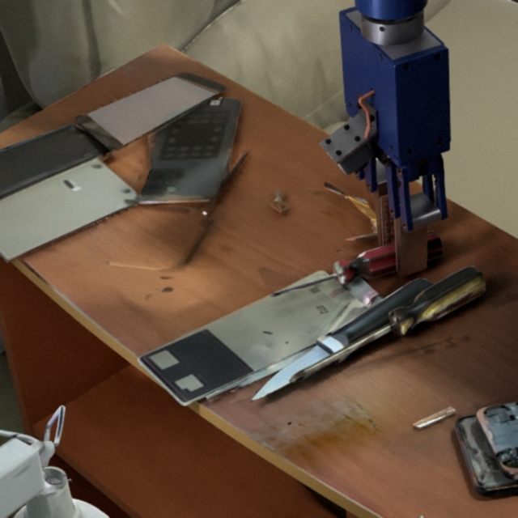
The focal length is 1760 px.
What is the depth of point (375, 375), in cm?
119.7
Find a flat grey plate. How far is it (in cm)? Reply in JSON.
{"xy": [22, 215], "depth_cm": 137.1}
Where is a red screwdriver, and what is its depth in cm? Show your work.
Pixel: (383, 265)
Opposite edges: (270, 295), (395, 256)
Apparent span = sqrt((395 - 270)^2 + (295 - 256)^2) = 131 px
True span ≈ 9.6 cm
Distance = focal length * true span / apparent span = 1760 * 9.6 / 131 = 129.0 cm
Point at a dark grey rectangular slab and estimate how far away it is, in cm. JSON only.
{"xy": [27, 163], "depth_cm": 142.6}
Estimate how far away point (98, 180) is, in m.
1.400
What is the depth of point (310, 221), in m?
1.340
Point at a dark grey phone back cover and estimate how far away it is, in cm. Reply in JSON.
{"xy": [176, 151], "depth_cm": 142.3}
